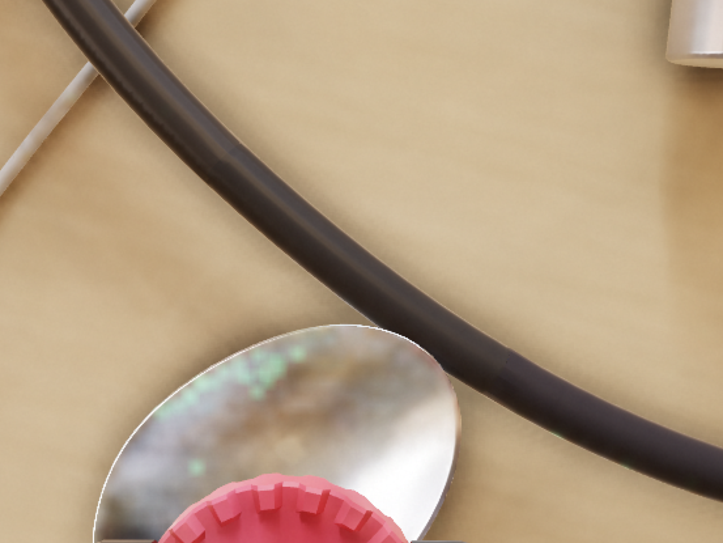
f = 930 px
For the log: distance between the thin wire at pixel (76, 87) and the point at (134, 234)? Answer in inches. No need to be exact.
1 inch
Depth of the thin wire at pixel (76, 87) from the viewer?
1) 5 inches
2) 3 inches
1
is the point at (538, 530) nearer to camera compared to the point at (340, 255)
1) Yes
2) No
2
Tell me if the point at (693, 382) is nearer to the camera than 7.8 inches.
1) No
2) Yes
2
distance camera the point at (289, 450)
1) 5 inches
2) 3 inches
1
